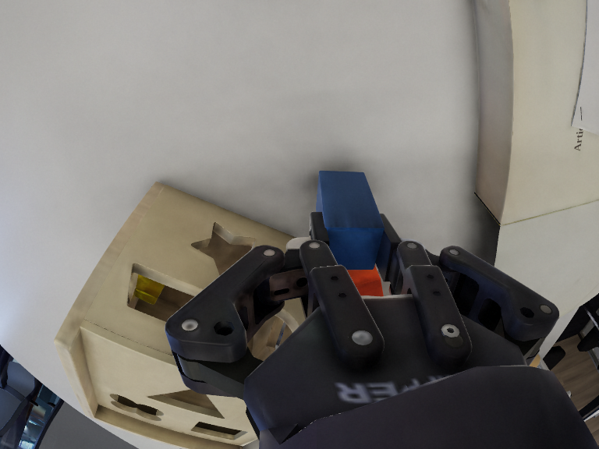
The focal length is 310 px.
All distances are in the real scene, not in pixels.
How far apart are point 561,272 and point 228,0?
33.9 cm

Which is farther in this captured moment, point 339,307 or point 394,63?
point 394,63

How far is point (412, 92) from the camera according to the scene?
0.571ft

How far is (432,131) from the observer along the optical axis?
0.620ft

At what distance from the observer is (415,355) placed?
0.074 meters

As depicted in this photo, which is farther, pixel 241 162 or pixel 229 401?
pixel 241 162

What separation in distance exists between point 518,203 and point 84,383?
0.943ft

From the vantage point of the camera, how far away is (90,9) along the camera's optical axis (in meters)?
0.133

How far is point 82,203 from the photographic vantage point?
0.219 meters

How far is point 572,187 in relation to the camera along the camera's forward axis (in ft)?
0.530

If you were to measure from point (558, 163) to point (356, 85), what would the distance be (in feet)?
0.477

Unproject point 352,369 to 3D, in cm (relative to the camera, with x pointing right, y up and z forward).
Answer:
(1.3, -3.6, 7.1)

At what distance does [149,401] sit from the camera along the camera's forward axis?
0.494ft

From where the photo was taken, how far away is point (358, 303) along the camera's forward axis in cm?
8.5

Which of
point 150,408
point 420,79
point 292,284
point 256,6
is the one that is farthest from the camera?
point 150,408

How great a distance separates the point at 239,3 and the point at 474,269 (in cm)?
18.1

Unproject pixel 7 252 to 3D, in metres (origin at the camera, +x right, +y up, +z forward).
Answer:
(-0.356, -0.034, 0.256)
